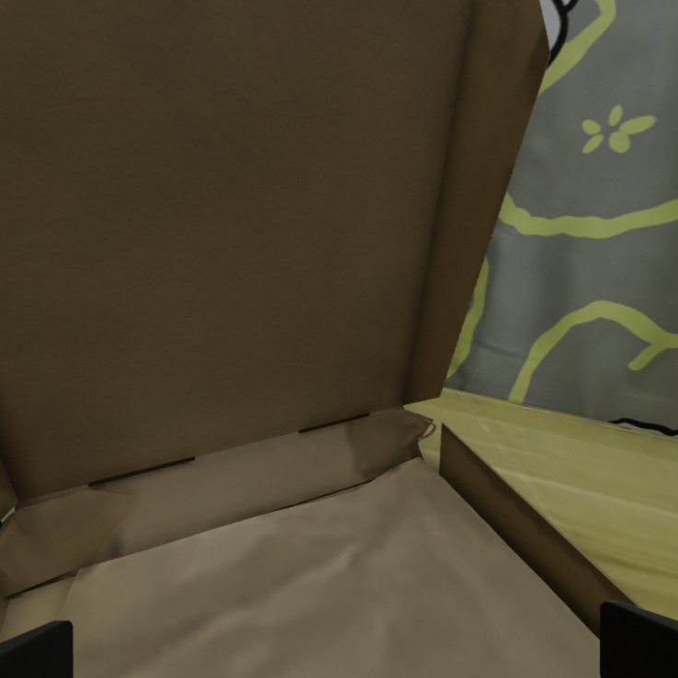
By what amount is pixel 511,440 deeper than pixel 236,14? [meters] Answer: 0.166 meters
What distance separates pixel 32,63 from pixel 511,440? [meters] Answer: 0.343 meters
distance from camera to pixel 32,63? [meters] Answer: 0.110 meters
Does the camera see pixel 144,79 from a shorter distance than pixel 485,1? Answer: Yes
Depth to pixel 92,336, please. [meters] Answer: 0.150 meters
